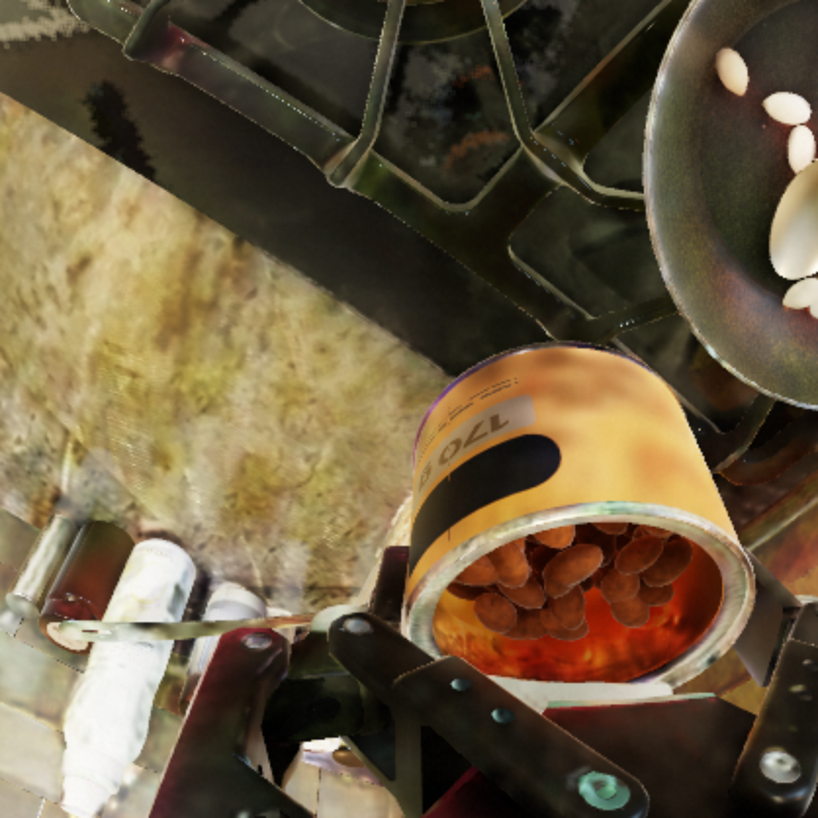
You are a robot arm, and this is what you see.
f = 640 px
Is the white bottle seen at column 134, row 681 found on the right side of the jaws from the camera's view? no
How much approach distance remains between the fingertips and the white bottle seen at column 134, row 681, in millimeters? 131 mm
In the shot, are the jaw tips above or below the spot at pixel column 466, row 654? above
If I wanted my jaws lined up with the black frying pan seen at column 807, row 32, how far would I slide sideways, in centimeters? right: 10.2 cm
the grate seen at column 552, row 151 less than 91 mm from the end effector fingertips no
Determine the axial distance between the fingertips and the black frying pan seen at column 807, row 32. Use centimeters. 5.6 cm
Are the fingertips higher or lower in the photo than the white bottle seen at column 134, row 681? higher
